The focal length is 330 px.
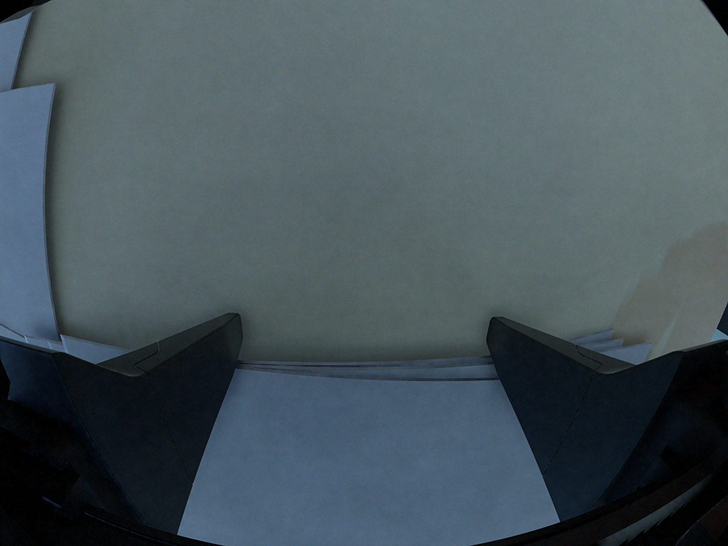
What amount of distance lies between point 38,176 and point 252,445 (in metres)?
0.139

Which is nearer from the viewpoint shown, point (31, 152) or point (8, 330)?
point (31, 152)

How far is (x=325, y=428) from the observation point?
111mm

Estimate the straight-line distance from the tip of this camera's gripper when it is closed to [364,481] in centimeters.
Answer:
7.1

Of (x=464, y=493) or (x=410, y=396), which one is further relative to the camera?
(x=464, y=493)

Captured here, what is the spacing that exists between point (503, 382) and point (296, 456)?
8.3 cm

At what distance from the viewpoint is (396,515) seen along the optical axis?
5.27 inches

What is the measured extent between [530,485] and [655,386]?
13.7 centimetres

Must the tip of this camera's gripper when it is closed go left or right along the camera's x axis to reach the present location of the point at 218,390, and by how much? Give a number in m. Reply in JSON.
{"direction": "left", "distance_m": 0.044}

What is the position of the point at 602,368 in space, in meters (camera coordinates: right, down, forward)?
(0.056, 0.022, 0.061)

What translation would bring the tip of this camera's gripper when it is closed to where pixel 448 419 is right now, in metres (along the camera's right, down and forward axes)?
(0.031, 0.035, 0.004)

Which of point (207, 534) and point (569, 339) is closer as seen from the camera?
point (569, 339)

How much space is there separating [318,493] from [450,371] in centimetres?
8.3

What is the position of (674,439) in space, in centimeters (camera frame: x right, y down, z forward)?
(6.0, 3.2, 3.7)

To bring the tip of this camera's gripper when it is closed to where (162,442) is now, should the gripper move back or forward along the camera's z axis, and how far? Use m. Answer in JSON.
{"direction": "back", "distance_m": 0.053}

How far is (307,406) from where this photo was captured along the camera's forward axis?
0.107 meters

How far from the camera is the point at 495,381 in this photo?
0.361 feet

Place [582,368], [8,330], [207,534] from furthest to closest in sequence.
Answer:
1. [207,534]
2. [8,330]
3. [582,368]

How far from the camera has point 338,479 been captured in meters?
0.121

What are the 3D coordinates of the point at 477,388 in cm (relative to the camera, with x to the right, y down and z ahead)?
(4.1, 4.2, 11.0)

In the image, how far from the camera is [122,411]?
1.80 inches

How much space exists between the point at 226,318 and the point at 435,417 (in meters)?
0.082

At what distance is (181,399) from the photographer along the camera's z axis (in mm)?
66

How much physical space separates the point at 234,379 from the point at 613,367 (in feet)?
0.365

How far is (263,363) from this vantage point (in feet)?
0.339

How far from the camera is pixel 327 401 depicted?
107mm

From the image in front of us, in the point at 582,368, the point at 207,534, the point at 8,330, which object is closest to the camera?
the point at 582,368
